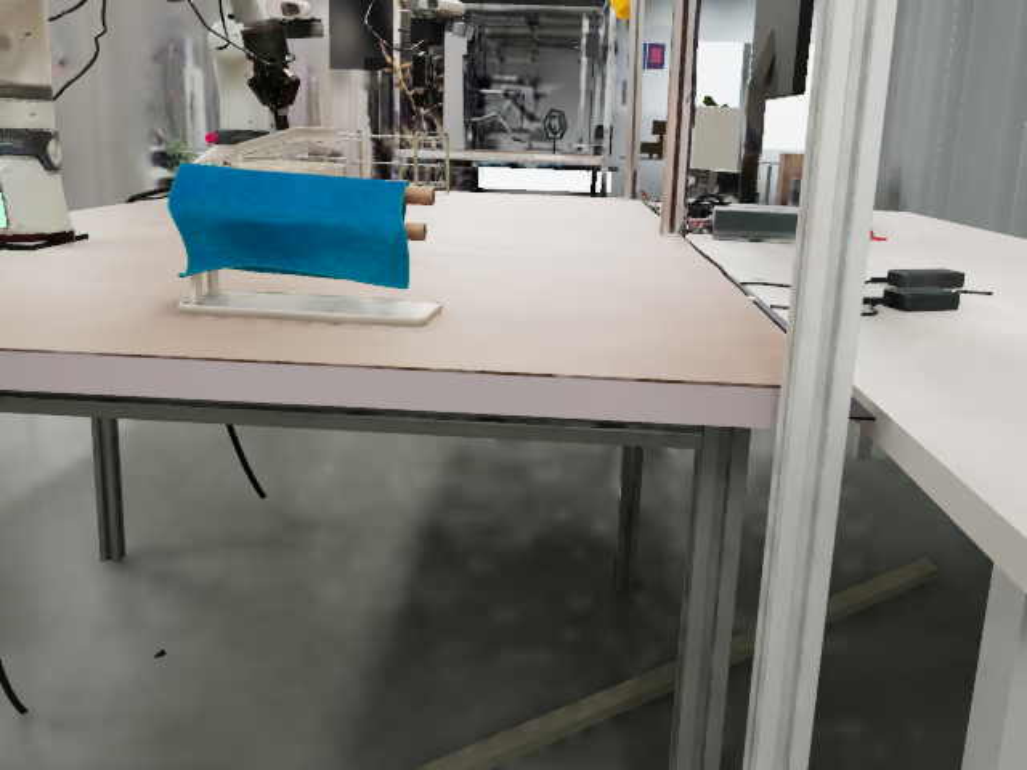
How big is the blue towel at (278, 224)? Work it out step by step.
True size ~ 21.8 cm
Edges: (173, 219), (405, 231)
Apparent size = sqrt((405 - 173)**2 + (231 - 219)**2) = 232 px
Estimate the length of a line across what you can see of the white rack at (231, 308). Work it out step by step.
True size ~ 24.0 cm
Edges: (191, 291), (442, 306)
Apparent size = sqrt((442 - 191)**2 + (306 - 291)**2) = 251 px
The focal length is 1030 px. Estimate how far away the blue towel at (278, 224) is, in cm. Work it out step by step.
Distance = focal length * true size / apparent size = 1030 * 21.8 / 232 = 96.8 cm
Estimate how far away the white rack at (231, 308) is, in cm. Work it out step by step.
Distance = focal length * true size / apparent size = 1030 * 24.0 / 251 = 98.5 cm
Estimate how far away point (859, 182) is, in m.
0.67
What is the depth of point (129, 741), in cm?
152.2
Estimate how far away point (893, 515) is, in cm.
257.2
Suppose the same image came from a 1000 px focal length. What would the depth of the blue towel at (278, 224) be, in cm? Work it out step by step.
Distance = focal length * true size / apparent size = 1000 * 21.8 / 232 = 94.0 cm
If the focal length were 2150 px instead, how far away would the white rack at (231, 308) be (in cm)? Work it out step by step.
Distance = focal length * true size / apparent size = 2150 * 24.0 / 251 = 205.6 cm
